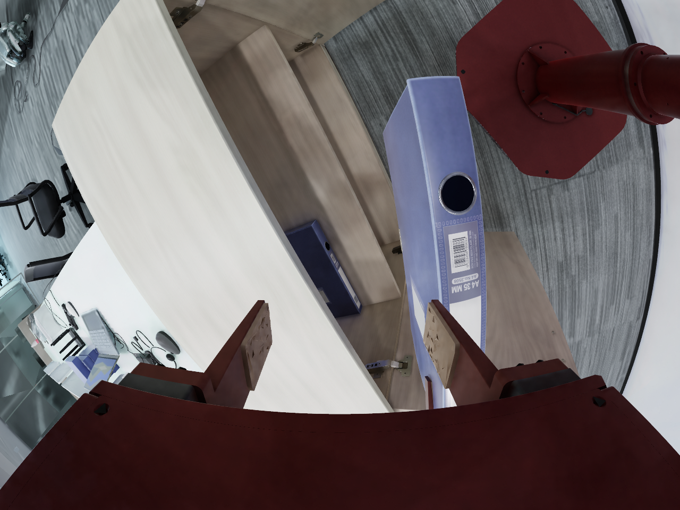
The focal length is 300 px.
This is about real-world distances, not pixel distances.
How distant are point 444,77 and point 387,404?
1.759ft

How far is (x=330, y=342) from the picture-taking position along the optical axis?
44.3 centimetres

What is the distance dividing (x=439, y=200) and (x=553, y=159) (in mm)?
872

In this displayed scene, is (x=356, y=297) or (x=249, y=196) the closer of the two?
(x=249, y=196)

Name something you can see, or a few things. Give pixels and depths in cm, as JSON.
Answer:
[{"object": "grey rectangular slab", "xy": [94, 330], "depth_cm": 111.4}]

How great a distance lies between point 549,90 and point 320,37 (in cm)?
74.4

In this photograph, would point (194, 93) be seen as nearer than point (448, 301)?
No

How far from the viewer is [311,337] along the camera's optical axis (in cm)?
44.8

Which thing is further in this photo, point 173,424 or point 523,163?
point 523,163

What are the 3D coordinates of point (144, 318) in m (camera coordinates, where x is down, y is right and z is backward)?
(0.230, -0.710, -0.895)

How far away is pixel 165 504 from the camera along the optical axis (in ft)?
0.099

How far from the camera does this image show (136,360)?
3.820ft

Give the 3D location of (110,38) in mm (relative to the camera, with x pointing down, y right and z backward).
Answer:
(-332, -352, -267)

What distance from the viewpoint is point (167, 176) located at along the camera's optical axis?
1.204 feet

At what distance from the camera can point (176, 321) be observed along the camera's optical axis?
0.548 m

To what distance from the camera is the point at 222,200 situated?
0.362 metres

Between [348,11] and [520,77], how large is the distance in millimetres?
575

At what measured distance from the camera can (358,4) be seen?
711mm
